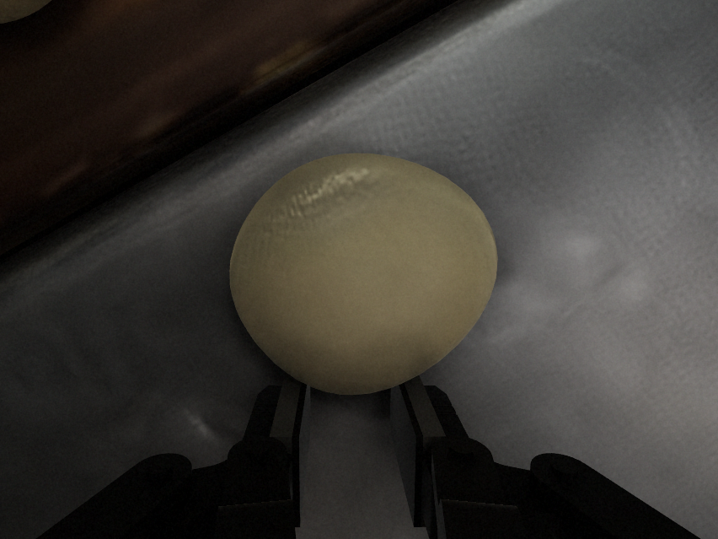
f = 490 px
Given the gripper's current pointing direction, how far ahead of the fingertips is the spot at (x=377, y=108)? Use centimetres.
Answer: 1.4
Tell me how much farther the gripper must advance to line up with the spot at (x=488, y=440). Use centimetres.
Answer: 1.1
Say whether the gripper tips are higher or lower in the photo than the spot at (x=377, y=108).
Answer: Lower
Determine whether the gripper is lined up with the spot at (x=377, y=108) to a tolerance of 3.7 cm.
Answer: No
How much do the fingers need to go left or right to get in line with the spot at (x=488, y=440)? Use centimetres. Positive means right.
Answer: 4.3
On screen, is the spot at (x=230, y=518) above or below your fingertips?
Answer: Below
